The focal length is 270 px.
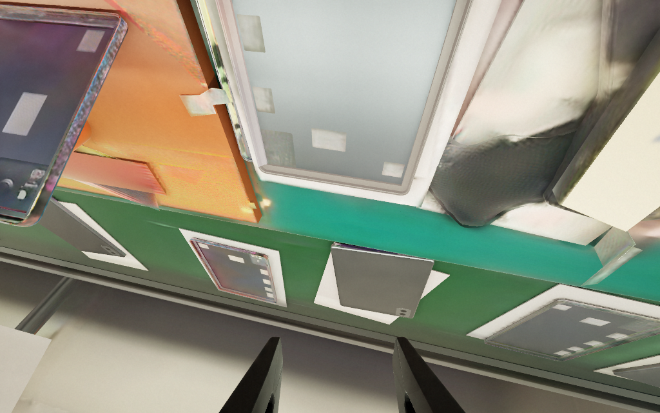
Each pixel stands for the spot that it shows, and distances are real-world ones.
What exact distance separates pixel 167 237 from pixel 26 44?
1.425 feet

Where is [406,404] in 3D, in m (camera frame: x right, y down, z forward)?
(0.023, 0.058, 0.078)

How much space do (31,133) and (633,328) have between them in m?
0.80

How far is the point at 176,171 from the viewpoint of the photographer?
341 millimetres

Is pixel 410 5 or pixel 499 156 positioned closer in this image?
pixel 410 5

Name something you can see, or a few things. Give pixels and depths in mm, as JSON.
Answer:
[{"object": "dark grey cloth", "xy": [481, 190], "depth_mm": 258}, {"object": "dark grey display panel", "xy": [539, 337], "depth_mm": 540}]

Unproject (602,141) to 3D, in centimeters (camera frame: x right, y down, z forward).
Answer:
(18.5, -4.4, 17.9)

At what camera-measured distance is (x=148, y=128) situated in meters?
0.29

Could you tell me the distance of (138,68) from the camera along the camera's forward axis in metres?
0.24

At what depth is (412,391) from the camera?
0.233 feet

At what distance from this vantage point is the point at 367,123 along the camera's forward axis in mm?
237

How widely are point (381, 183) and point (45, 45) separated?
309 millimetres

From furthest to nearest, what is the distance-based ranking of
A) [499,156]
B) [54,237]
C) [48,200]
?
[54,237]
[499,156]
[48,200]

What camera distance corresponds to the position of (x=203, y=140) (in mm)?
289

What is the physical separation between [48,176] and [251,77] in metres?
0.16

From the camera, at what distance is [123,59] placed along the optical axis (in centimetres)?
23.7

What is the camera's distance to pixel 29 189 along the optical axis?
179 millimetres

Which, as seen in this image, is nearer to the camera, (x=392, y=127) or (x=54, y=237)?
(x=392, y=127)
